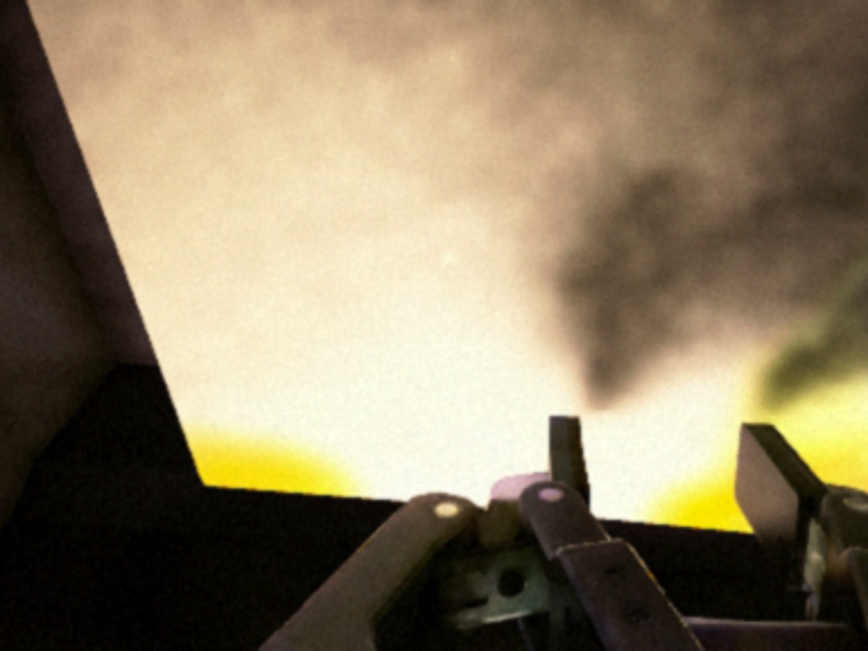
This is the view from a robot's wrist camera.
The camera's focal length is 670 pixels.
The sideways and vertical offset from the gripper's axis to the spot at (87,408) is 23.7 cm to the left and 4.0 cm down.
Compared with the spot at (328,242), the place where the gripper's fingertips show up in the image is lower.
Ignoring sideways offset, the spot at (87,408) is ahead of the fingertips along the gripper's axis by 12.3 cm.
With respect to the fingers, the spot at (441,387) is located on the left.
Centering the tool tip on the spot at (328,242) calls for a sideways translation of 8.2 cm to the left.
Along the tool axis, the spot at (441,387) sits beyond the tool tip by 2.1 cm.
